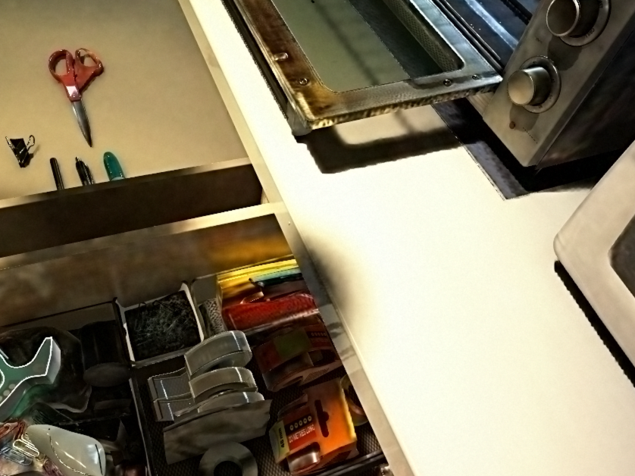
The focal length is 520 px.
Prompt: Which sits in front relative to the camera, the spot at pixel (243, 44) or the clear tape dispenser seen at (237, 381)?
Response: Closer: the clear tape dispenser seen at (237, 381)

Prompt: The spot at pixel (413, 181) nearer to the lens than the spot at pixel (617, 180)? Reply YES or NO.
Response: NO.

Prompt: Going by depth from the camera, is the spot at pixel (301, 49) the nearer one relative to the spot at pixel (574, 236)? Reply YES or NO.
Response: NO.

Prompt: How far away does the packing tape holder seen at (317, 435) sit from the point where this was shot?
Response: Roughly 0.435 meters from the viewpoint.

